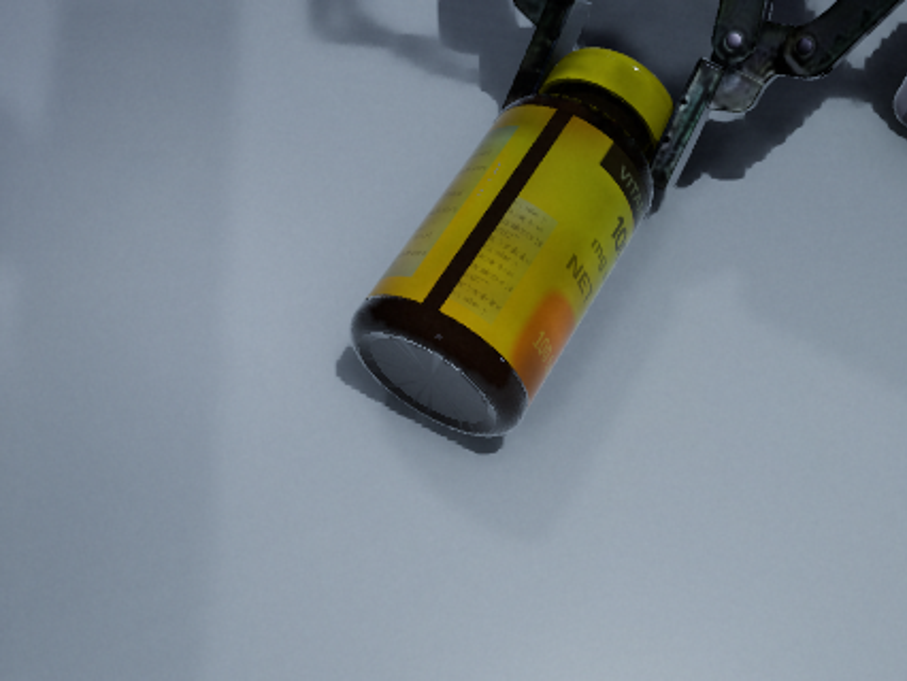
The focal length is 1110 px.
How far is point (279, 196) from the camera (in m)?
0.330
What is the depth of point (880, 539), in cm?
29.8
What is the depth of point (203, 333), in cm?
30.8
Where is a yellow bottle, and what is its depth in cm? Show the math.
Position in the image: (509, 281)
Opposite edges: (434, 204), (593, 301)
Size in the image = √((593 - 434)² + (301 - 204)²) = 186 px
Physical size ≈ 4.8 cm
Depth = focal length · physical size / size in the image = 1110 · 4.8 / 186 = 28.6 cm
